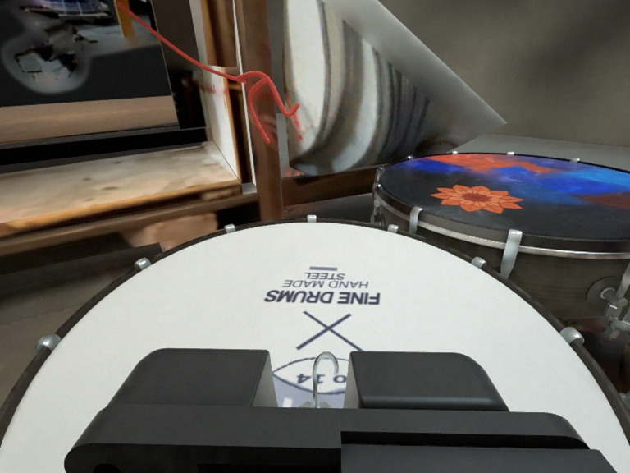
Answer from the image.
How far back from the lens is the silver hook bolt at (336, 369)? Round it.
Relative to the camera, the silver hook bolt at (336, 369) sits at a depth of 6 inches.
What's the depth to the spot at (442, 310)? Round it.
The range from the camera to the spot at (442, 310) is 10 inches.
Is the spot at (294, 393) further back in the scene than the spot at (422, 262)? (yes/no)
No.
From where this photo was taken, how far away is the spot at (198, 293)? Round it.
The spot at (198, 293) lies at roughly 11 inches from the camera.
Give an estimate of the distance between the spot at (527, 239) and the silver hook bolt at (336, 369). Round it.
distance from the spot at (527, 239) to the silver hook bolt at (336, 369) is roughly 10 inches
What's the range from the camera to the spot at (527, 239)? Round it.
The image puts the spot at (527, 239) at a depth of 12 inches.
